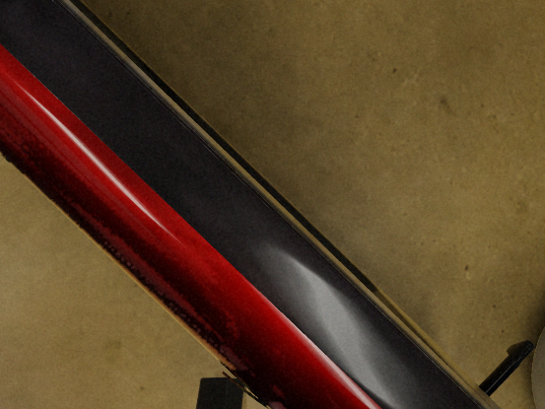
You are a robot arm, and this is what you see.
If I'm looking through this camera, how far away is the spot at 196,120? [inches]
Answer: 15.5 in.
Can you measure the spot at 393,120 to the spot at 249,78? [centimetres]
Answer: Estimated: 8.5 cm.
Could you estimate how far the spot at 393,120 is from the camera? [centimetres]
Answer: Depth: 43.0 cm.
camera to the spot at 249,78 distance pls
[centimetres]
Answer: I'd say 42.8 cm.
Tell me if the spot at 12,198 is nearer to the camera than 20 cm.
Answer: No.
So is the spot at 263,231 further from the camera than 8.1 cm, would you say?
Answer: Yes.
